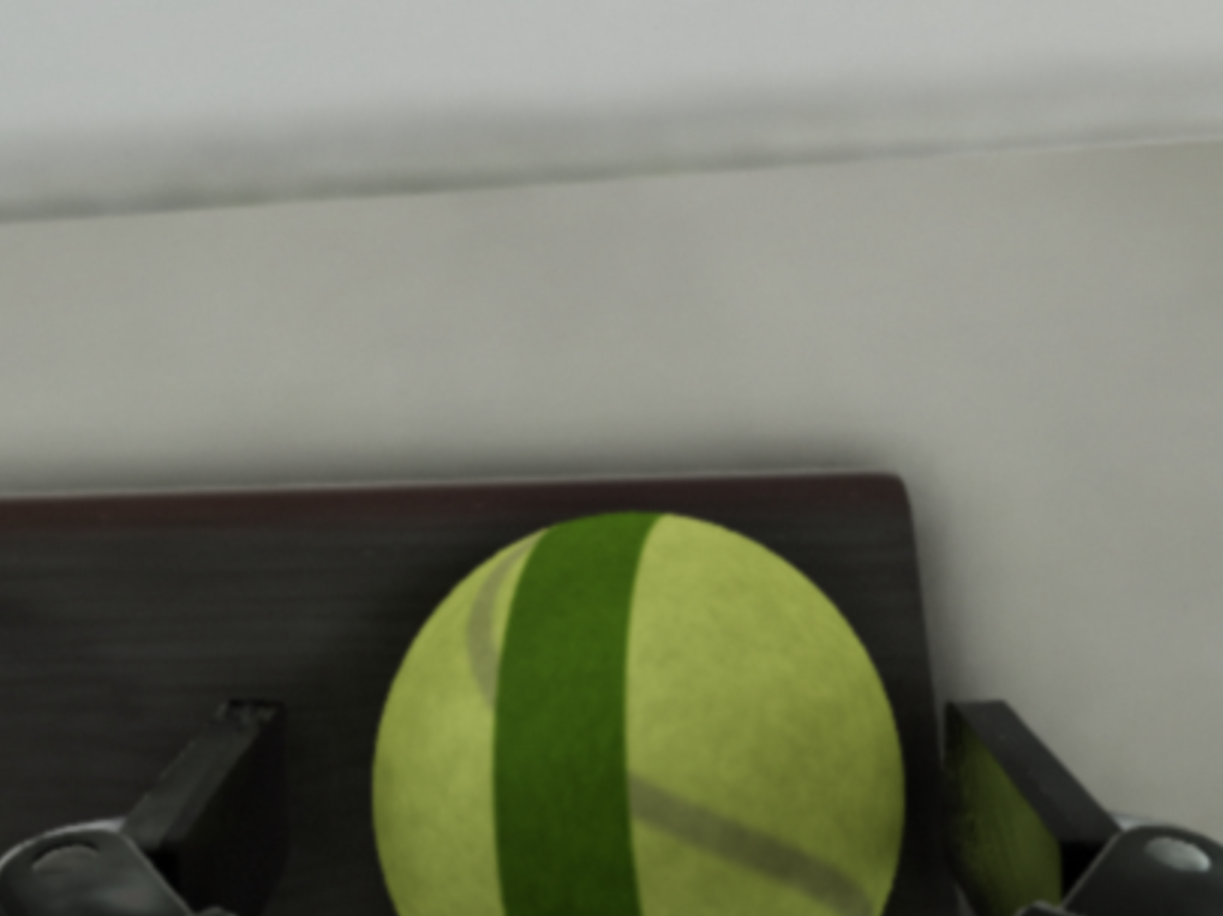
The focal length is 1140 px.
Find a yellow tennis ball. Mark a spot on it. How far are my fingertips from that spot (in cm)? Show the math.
Where the fingertips would meet: pixel (613, 733), depth: about 16.0 cm
Yellow tennis ball: pixel (593, 764), depth: about 11.3 cm
Ahead = object depth - fingertip depth = 11.3 - 16.0 = -4.7 cm
Right of the fingertips: about -0.3 cm
Down from the fingertips: about -1.2 cm
Straight-line distance = sqrt(ahead^2 + right^2 + down^2) = sqrt((-4.7)^2 + (-0.3)^2 + (-1.2)^2) = 4.9 cm
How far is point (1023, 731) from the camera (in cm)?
13.4
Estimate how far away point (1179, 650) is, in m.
0.180
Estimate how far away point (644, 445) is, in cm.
19.2
